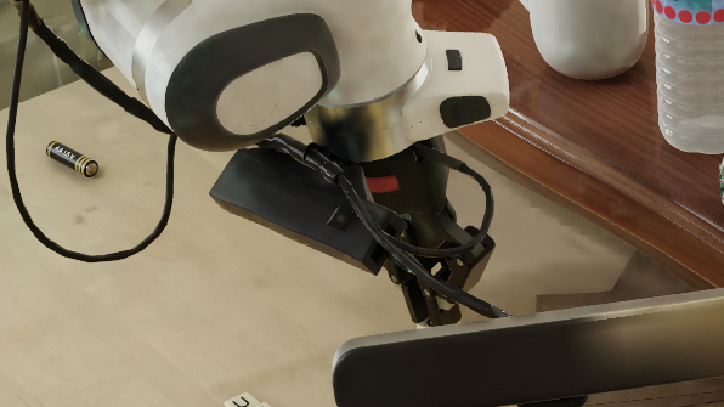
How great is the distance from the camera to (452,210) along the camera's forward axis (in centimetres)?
186.7

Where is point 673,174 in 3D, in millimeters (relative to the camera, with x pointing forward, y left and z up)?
(1858, -200, 19)

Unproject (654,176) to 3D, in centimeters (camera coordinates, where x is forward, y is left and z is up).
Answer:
(185.8, -18.8, 1.7)

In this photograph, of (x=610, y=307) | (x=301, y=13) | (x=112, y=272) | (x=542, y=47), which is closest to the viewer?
(x=610, y=307)

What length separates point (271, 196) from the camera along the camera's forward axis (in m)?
1.813

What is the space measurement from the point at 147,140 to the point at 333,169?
521mm

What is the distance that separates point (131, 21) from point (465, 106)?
0.216 m

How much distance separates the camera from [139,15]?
5.746 ft

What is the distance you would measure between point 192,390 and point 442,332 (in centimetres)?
86.9

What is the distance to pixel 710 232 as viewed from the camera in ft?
5.923

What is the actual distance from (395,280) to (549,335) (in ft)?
2.731

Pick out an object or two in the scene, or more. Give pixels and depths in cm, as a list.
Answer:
- white mug [598, 7]: 192.7 cm
- battery [73, 157]: 223.0 cm

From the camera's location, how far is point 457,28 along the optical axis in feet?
6.733

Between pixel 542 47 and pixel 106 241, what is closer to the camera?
pixel 542 47

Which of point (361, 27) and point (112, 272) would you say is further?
point (112, 272)

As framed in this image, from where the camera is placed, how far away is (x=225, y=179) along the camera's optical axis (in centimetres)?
183.6

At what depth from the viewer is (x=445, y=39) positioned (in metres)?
1.835

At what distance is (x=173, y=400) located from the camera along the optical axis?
77.32 inches
